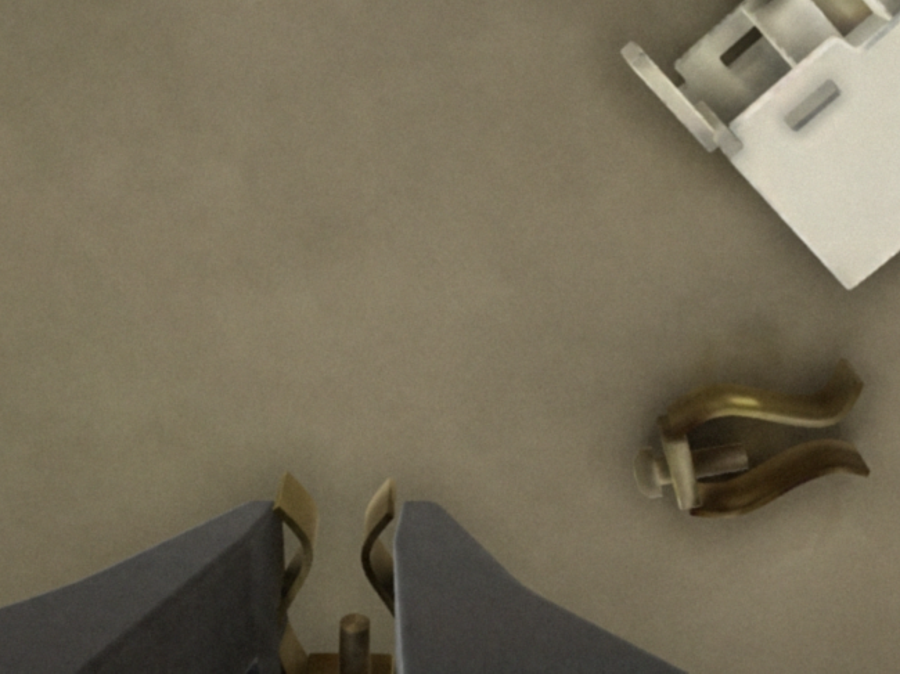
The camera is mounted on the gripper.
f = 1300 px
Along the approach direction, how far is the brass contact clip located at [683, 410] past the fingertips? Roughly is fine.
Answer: 0.02 m.
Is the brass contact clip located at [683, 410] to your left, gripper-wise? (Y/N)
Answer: N.
